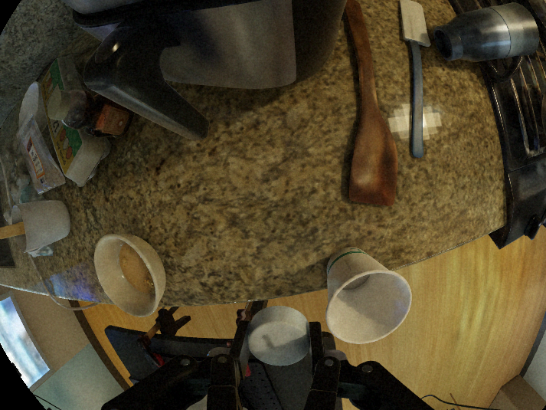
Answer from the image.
Prompt: How far off is the paper cup from whoever took this picture? I need it in cm. Roughly is fine. Tell me briefly.
Response: The camera is 27cm from the paper cup.

Prompt: 10cm forward along the gripper axis — would that still leave it short of the metal container at (482, 31)? Reply YES or NO.
Response: NO

Prompt: How big is the gap between the gripper tips and the white bowl at (141, 301)? I need it in cm. Roughly is fine. Tell me briefly.
Response: 28cm, roughly.

Prompt: How far away from the fingertips is the wooden utensil at (369, 165)? I need it in cm. Roughly is fine. Tell me briefly.
Response: Roughly 22cm.

Prompt: How much higher or lower than the tool line is the metal container at (482, 31), as seen by the wrist camera? I need it in cm. Roughly is fine. Tell me briefly.
Response: The metal container at (482, 31) is 32cm up.

Prompt: Is the metal container at (482, 31) located on the left relative to the gripper in this image? Reply YES or NO.
Response: NO

Prompt: Which way, and how far, should the hand shift sideways to be centered on the paper cup? I need it in cm. Roughly is fine. Tell me briefly.
Response: Approximately 10cm right.

